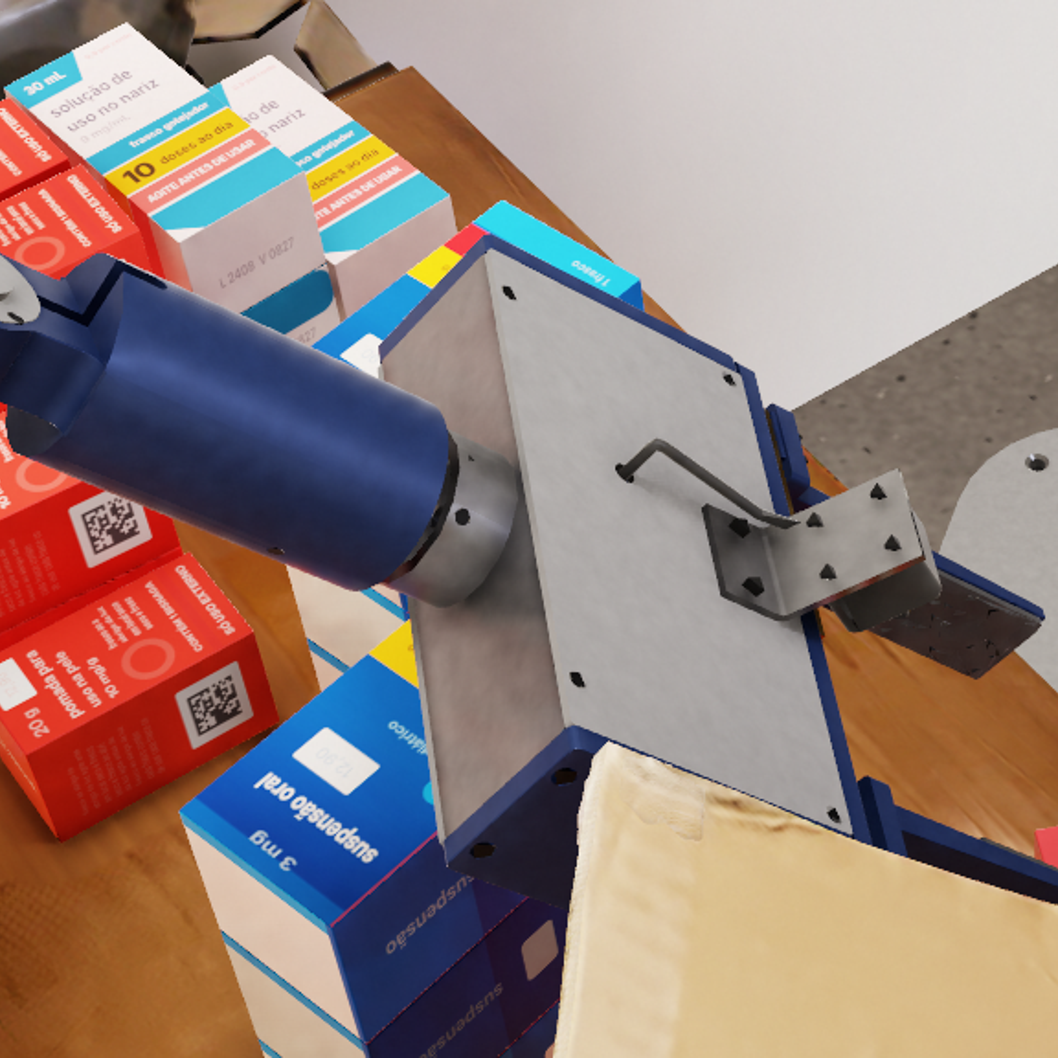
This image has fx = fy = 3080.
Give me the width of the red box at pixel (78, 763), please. about 6.0 cm
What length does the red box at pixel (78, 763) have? about 8.6 cm
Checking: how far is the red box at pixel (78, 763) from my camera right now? about 92.6 cm
